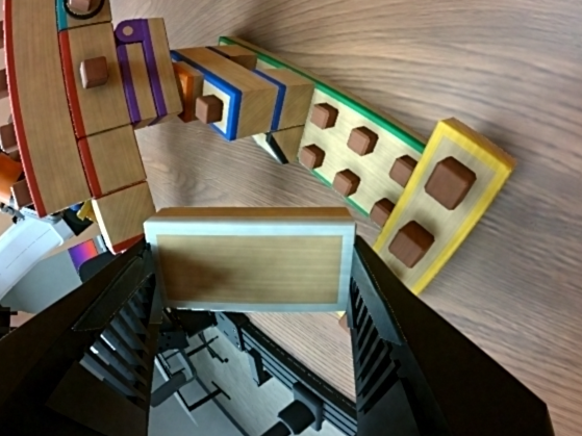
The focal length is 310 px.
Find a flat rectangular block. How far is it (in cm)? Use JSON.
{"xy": [300, 274], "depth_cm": 9.3}
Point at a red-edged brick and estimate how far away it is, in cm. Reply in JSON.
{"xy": [96, 58], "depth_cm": 12.3}
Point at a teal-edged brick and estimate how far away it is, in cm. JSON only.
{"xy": [94, 2], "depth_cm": 12.1}
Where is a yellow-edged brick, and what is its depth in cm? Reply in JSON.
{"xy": [448, 160], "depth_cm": 9.5}
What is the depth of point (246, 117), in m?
0.171
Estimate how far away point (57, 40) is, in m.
0.116
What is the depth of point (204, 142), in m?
0.371
